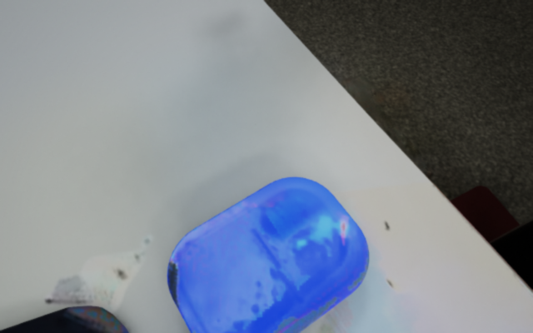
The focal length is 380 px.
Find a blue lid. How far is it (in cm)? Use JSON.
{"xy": [250, 275], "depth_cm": 25.4}
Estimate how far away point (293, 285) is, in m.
0.252
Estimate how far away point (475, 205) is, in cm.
117.6
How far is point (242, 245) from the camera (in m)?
0.264
